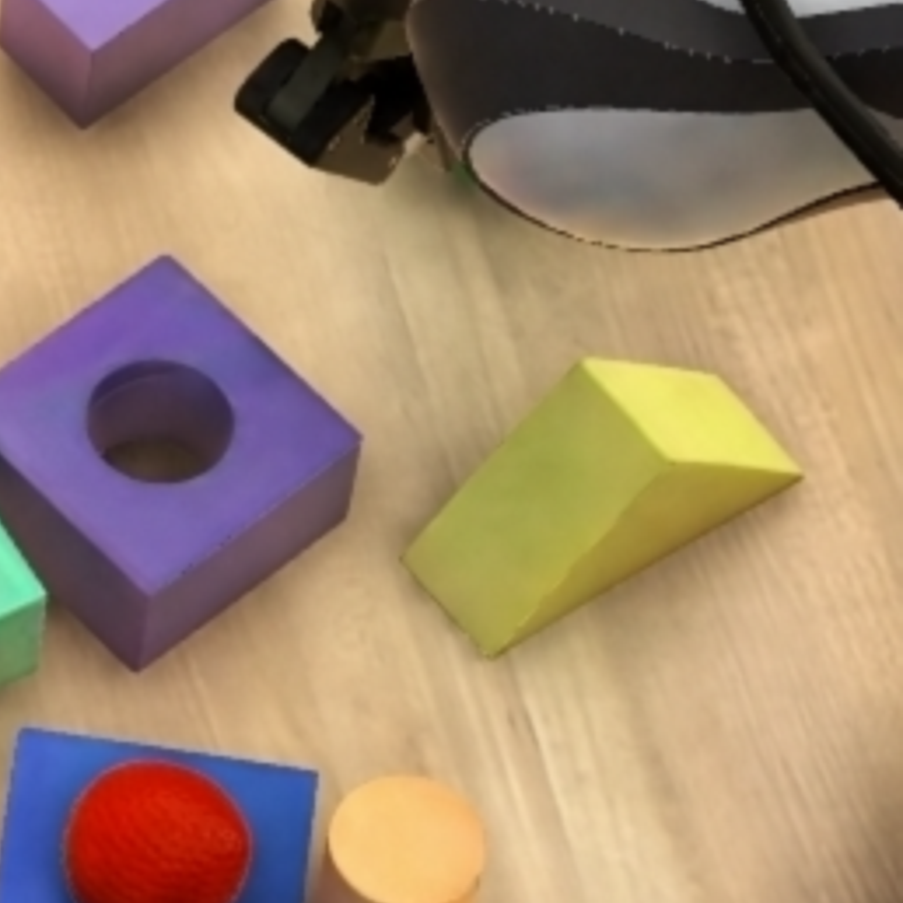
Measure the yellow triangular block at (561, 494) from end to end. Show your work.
Physical span ≈ 10.1 cm
Endpoints: (417, 579), (734, 394)
Apparent span = √((734 − 417)² + (579 − 394)²) = 367 px
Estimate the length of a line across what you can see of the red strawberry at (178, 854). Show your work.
Physical span ≈ 4.7 cm
Endpoints: (63, 854), (251, 854)
Apparent span = 251 − 63 = 188 px
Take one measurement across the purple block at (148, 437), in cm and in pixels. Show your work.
Physical span ≈ 8.4 cm
Endpoints: (65, 322), (258, 587)
Apparent span = √((258 − 65)² + (587 − 322)²) = 328 px
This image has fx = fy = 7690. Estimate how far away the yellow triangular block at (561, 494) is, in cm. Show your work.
Distance = focal length × physical span ÷ apparent span = 7690 × 10.1 ÷ 367 = 211.6 cm
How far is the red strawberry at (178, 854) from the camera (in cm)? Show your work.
Distance = focal length × physical span ÷ apparent span = 7690 × 4.7 ÷ 188 = 192.2 cm
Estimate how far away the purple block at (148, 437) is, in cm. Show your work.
Distance = focal length × physical span ÷ apparent span = 7690 × 8.4 ÷ 328 = 196.9 cm
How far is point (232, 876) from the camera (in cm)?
185.6
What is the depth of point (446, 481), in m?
2.00
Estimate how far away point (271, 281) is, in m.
2.03
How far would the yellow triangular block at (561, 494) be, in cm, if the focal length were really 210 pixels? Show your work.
Distance = focal length × physical span ÷ apparent span = 210 × 10.1 ÷ 367 = 5.8 cm
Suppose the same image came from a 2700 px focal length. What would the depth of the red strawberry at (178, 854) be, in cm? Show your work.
Distance = focal length × physical span ÷ apparent span = 2700 × 4.7 ÷ 188 = 67.5 cm
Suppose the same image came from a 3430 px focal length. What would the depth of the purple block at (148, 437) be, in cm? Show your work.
Distance = focal length × physical span ÷ apparent span = 3430 × 8.4 ÷ 328 = 87.8 cm
